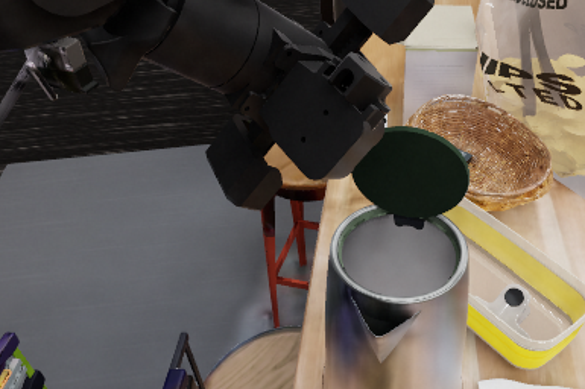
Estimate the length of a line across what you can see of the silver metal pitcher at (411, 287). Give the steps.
True size ≈ 12.1 cm
Opposite edges: (326, 285), (469, 290)
Size in pixels = √((469 - 326)² + (290 - 285)²) = 143 px
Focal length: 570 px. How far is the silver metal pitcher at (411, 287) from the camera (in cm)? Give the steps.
Depth = focal length × true size / size in pixels = 570 × 12.1 / 143 = 48.2 cm
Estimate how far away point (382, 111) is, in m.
0.303
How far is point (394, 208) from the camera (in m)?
0.519
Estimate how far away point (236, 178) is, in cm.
37.6
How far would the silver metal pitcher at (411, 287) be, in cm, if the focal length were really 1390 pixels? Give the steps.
Depth = focal length × true size / size in pixels = 1390 × 12.1 / 143 = 117.6 cm
